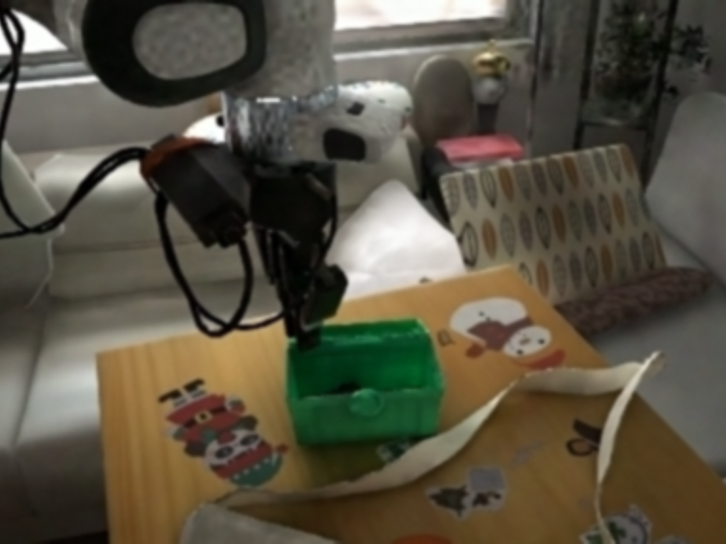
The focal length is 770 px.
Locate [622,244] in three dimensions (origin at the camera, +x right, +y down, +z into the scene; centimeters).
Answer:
(61.5, -6.5, 181.2)

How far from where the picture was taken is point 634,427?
2.314 ft

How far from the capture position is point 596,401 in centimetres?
73.7

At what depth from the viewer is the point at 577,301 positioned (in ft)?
5.587

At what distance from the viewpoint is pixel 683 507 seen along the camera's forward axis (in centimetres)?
62.7

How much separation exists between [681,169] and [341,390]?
5.069ft

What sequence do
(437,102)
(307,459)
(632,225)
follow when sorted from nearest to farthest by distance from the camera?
(307,459), (632,225), (437,102)

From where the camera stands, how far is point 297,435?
68.8 centimetres

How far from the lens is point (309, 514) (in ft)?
2.067

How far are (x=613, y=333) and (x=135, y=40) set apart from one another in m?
1.439

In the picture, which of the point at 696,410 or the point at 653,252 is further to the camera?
the point at 653,252

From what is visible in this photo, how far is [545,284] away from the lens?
171.2 centimetres

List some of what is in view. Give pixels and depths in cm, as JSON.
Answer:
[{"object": "gold ornament", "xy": [488, 70], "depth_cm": 227.5}, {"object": "green box", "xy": [411, 382], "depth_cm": 75.4}, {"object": "tote bag", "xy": [405, 471], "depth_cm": 65.1}, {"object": "cushion", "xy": [677, 280], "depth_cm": 176.3}]

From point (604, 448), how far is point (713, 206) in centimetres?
137.0

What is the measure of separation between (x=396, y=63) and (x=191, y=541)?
1.936m

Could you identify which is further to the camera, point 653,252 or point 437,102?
point 437,102

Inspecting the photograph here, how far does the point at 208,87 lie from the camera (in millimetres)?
488

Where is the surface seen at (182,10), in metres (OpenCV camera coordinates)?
(-0.106, -0.154, 0.452)
